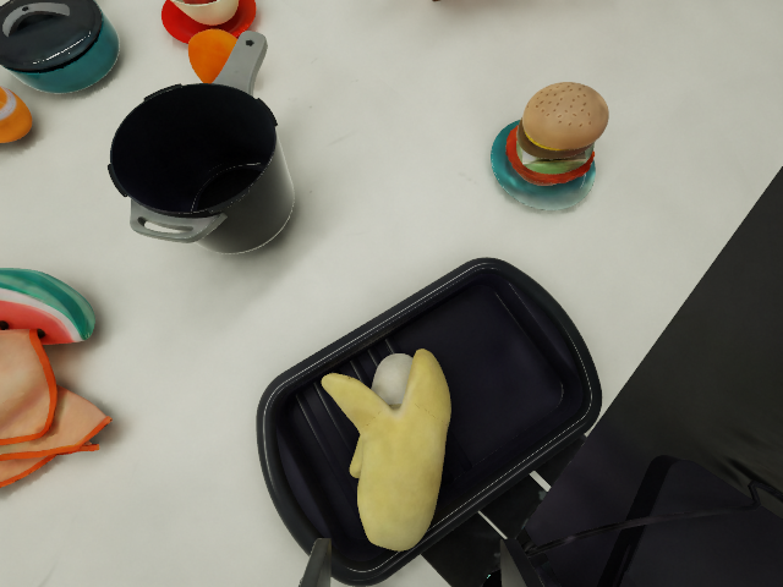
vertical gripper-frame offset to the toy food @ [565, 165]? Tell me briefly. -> 243 mm up.
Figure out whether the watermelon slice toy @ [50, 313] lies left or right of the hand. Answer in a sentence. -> I'm going with left.
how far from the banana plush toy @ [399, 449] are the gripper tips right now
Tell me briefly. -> Roughly 61 mm.
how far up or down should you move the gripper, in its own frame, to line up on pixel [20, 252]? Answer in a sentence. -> The up/down move of the end effector in its own frame that lines it up with pixel [20, 252] is 170 mm up.
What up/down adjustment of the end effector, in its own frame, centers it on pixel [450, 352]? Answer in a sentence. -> The gripper's vertical error to pixel [450, 352], expressed in its own frame, is 80 mm up.
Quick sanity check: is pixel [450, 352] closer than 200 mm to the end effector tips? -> Yes
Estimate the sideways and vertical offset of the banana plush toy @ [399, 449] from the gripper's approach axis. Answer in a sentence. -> Go 6 mm left and 24 mm up.
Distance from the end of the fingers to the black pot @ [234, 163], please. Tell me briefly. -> Something like 344 mm.
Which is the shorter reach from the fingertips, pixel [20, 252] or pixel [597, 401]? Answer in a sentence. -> It's pixel [597, 401] that's closer.
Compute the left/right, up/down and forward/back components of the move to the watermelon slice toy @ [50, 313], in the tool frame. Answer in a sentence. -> The gripper should go 272 mm left, 111 mm up and 92 mm forward.
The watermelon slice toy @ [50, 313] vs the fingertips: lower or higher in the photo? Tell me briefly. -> The watermelon slice toy @ [50, 313] is higher in the photo.
